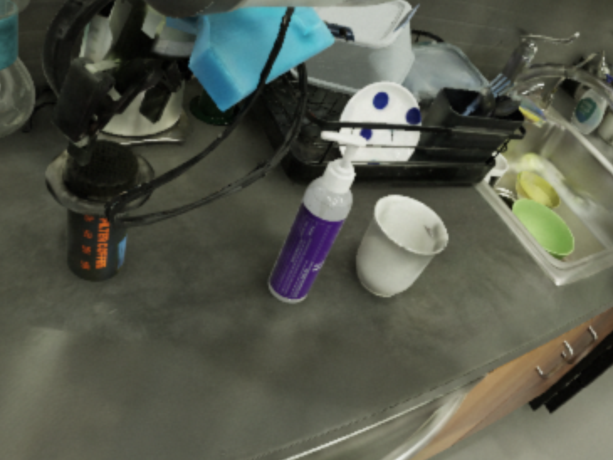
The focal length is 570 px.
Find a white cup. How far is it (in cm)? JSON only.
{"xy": [395, 220], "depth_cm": 66.6}
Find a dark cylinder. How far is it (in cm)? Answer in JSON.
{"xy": [108, 247], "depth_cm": 54.5}
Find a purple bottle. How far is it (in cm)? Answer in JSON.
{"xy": [289, 276], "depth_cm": 59.2}
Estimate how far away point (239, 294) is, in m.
0.615
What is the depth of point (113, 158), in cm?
50.7
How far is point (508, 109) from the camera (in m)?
0.739
